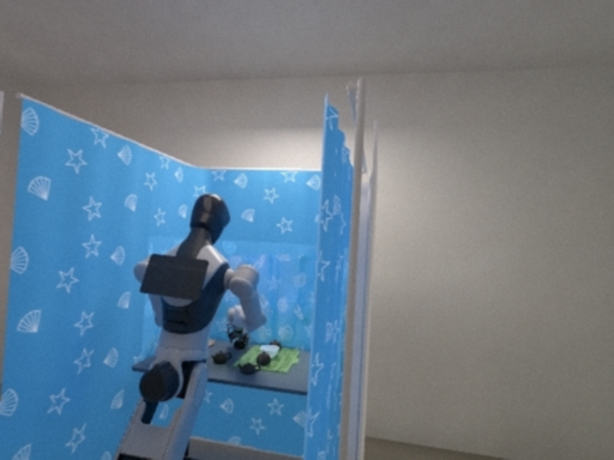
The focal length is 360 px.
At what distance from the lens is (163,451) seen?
1368mm

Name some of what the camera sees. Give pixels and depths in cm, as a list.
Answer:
- green drying mat (280, 362): 200.1 cm

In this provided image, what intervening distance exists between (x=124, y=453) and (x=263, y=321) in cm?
75.9

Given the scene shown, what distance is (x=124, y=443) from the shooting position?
1399 mm

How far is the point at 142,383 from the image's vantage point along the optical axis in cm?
141.0

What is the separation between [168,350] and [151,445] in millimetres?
351

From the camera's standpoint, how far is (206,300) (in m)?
1.565

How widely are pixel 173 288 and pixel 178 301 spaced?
0.076 meters

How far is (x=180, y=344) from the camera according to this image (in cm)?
153.0

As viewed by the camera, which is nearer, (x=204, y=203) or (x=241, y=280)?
(x=241, y=280)

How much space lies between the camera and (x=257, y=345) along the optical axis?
2.293 metres

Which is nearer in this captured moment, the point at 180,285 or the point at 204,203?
the point at 180,285

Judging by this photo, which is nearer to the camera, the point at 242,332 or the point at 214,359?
the point at 214,359

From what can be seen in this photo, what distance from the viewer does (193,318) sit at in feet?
5.080

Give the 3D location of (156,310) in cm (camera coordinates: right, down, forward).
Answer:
(-74.5, 40.1, 176.0)

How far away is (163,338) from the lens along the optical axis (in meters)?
1.555

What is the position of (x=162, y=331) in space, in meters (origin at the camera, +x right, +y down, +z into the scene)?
(-0.643, 0.451, 1.580)

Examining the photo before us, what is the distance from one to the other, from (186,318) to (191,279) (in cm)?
19.3
